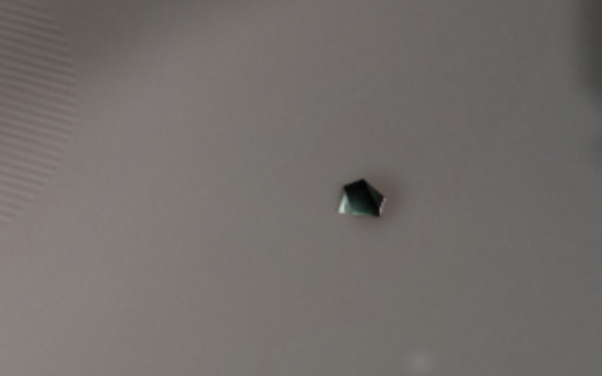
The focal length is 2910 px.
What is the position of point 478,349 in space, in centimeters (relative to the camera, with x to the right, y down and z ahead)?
(2.1, 1.9, 34.0)

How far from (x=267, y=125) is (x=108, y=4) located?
28 millimetres

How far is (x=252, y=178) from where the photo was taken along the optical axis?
1.160 ft

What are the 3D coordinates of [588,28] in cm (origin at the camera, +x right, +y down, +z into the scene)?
(3.5, -1.9, 35.5)

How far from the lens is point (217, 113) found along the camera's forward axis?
0.358m

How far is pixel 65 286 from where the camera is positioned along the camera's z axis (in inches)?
13.83

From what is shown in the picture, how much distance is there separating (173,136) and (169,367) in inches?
1.20

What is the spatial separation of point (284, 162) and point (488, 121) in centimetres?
2.5

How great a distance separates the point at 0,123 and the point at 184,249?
0.030m

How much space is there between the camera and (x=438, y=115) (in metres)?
0.353

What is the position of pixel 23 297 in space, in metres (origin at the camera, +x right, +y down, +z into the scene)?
(-0.034, 0.013, 0.351)

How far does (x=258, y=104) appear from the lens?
358 mm

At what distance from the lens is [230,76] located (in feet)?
1.181

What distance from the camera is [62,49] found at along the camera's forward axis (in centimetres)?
36.5

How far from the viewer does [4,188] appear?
358mm

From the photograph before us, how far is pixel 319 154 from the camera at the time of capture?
354 mm

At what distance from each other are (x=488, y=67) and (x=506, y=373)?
40 millimetres
